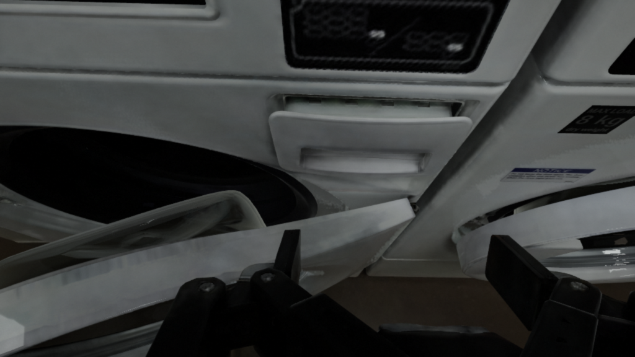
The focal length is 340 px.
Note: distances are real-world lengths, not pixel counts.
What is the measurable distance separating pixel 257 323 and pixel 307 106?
0.165 metres

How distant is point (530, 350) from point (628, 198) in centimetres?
35.2

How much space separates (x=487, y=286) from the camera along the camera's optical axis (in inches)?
39.82

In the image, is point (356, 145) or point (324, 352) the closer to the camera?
point (324, 352)

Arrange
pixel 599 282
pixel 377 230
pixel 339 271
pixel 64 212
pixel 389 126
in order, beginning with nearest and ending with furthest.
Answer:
pixel 389 126 < pixel 377 230 < pixel 339 271 < pixel 64 212 < pixel 599 282

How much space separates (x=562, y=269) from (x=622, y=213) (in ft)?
1.347

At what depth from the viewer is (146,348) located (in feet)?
1.932

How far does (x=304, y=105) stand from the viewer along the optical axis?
0.244 m

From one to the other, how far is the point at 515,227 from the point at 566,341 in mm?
363

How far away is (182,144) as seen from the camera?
32.99 inches

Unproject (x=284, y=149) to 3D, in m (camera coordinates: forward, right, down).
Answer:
(0.267, -0.026, -0.022)

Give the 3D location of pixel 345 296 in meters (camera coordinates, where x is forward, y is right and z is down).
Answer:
(1.000, 0.080, 0.343)

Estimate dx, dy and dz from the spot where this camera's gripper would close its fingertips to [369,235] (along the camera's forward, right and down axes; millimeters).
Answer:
(162, 15, 25)

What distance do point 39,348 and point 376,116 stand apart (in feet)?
1.832

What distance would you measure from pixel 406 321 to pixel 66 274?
914 millimetres

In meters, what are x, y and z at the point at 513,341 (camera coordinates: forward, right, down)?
(0.953, 0.543, 0.452)

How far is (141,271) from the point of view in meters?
0.248

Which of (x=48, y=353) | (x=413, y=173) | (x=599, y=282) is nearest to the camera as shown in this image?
(x=413, y=173)

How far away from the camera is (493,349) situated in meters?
0.088

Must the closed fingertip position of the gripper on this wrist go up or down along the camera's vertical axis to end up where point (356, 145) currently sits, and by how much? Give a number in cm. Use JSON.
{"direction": "up", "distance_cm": 5.4}

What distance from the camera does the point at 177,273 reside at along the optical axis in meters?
0.255

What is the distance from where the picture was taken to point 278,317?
0.324ft

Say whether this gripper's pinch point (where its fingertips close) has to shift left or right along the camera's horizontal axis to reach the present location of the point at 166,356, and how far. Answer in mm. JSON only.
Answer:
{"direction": "left", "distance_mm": 70}

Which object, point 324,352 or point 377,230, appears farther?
point 377,230

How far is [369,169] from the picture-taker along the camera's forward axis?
295 millimetres

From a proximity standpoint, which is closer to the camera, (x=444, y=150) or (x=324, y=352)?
(x=324, y=352)

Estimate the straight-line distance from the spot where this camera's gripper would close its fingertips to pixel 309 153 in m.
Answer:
0.140
